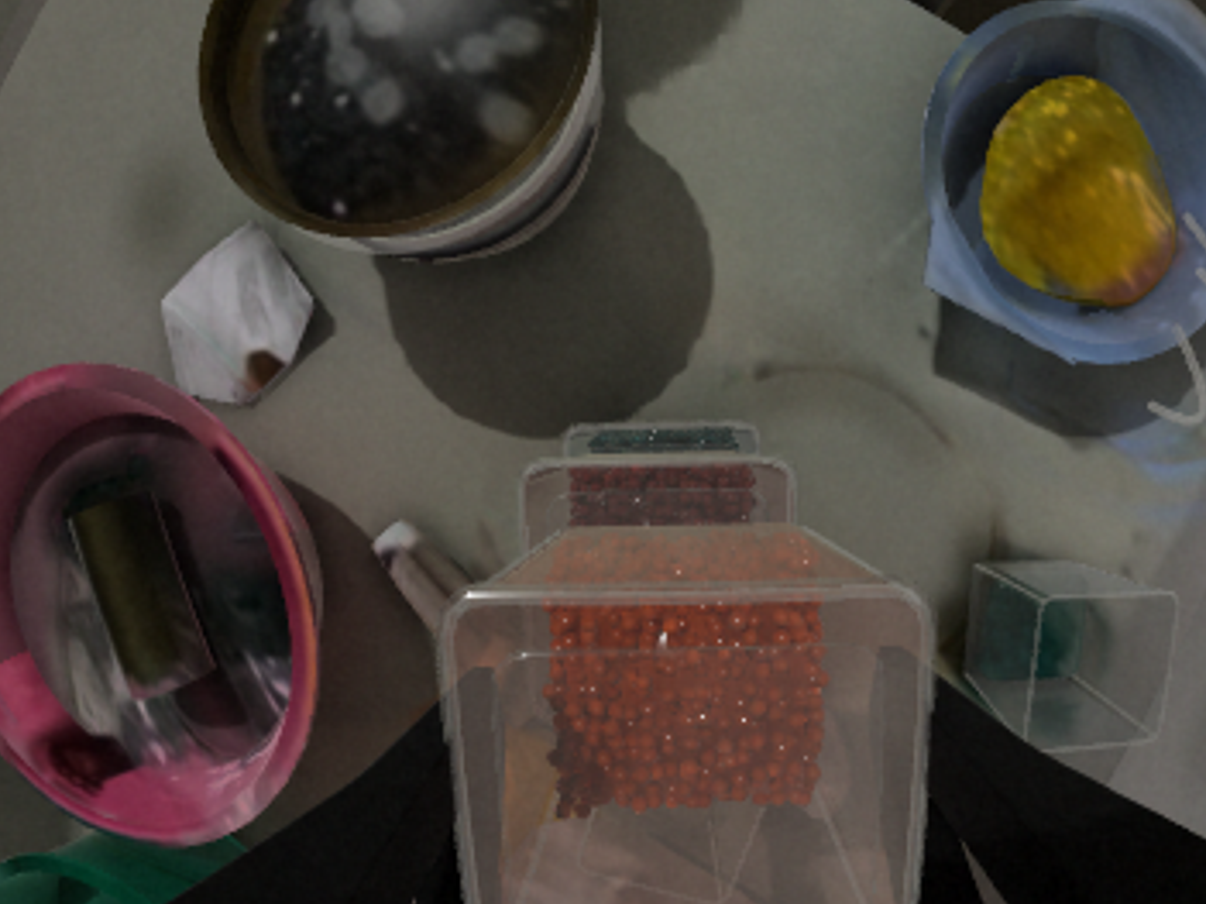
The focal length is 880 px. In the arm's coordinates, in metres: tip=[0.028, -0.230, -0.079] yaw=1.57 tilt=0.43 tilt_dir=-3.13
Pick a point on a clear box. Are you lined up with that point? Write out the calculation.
Clear box: pixel (1114, 651)
Where the gripper would land: (683, 661)
Offset right in the image ≈ 0.145 m
Offset up in the image ≈ -0.048 m
Image right, in the arm's axes = (cos(yaw), sin(yaw)) = (cos(1.57), sin(1.57)) = (0.001, 1.000)
Image up, in the arm's axes = (-sin(yaw), cos(yaw)) = (-1.000, 0.001)
Move = offset right · image right + offset up · image up = 0.145 · (0.001, 1.000) + (-0.048) · (-1.000, 0.001) = (0.048, 0.145) m
Target = tip + move = (0.028, -0.230) + (0.048, 0.145) = (0.076, -0.085) m
Length of the move = √(0.048² + 0.145²) = 0.153 m
Lined up (within 0.02 m)? 0.153 ≥ 0.02, so no
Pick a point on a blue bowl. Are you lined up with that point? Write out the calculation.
Blue bowl: pixel (1139, 60)
Where the gripper would land: (683, 661)
Offset right in the image ≈ 0.158 m
Offset up in the image ≈ 0.151 m
Image right, in the arm's axes = (cos(yaw), sin(yaw)) = (cos(1.57), sin(1.57)) = (0.001, 1.000)
Image up, in the arm's axes = (-sin(yaw), cos(yaw)) = (-1.000, 0.001)
Move = offset right · image right + offset up · image up = 0.158 · (0.001, 1.000) + 0.151 · (-1.000, 0.001) = (-0.151, 0.158) m
Target = tip + move = (0.028, -0.230) + (-0.151, 0.158) = (-0.123, -0.072) m
Length of the move = √((-0.151)² + 0.158²) = 0.219 m
Lined up (within 0.02 m)? 0.219 ≥ 0.02, so no
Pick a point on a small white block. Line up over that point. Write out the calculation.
Small white block: pixel (231, 314)
Where the gripper would land: (683, 661)
Offset right in the image ≈ -0.155 m
Offset up in the image ≈ 0.070 m
Image right, in the arm's axes = (cos(yaw), sin(yaw)) = (cos(1.57), sin(1.57)) = (0.001, 1.000)
Image up, in the arm's axes = (-sin(yaw), cos(yaw)) = (-1.000, 0.001)
Move = offset right · image right + offset up · image up = -0.155 · (0.001, 1.000) + 0.070 · (-1.000, 0.001) = (-0.070, -0.155) m
Target = tip + move = (0.028, -0.230) + (-0.070, -0.155) = (-0.042, -0.385) m
Length of the move = √((-0.070)² + (-0.155)²) = 0.170 m
Lined up to begin with (within 0.02 m)? 0.170 ≥ 0.02, so no
